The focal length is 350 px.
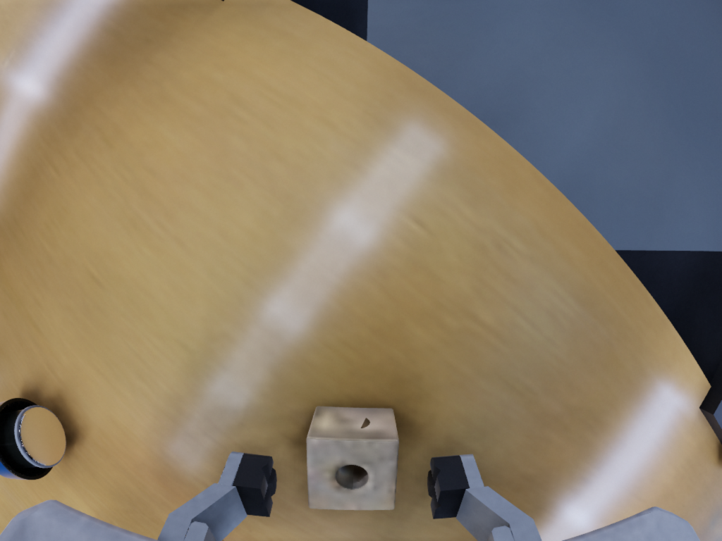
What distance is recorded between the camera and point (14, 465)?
9.5 centimetres

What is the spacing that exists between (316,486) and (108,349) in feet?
0.347

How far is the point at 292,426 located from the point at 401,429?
4.2 centimetres

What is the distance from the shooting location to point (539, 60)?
104.8 centimetres

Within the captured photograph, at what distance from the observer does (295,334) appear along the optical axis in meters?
0.124

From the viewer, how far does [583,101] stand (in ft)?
3.462

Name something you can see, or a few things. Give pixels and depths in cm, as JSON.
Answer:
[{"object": "white block", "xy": [355, 452], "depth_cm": 10.1}]

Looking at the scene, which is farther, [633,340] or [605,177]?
[605,177]

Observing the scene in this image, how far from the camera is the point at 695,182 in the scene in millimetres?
1066

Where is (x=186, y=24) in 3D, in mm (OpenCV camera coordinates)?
(-79, -111, 117)

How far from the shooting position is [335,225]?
0.122 m

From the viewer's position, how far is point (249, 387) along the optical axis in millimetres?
125

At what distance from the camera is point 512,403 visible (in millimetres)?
125

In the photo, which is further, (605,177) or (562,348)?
(605,177)

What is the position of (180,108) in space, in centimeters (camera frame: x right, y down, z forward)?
(-7.3, -6.6, 12.0)

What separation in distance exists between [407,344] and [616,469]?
0.139 m

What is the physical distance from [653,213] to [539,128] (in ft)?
2.065

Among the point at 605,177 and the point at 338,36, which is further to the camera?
the point at 605,177
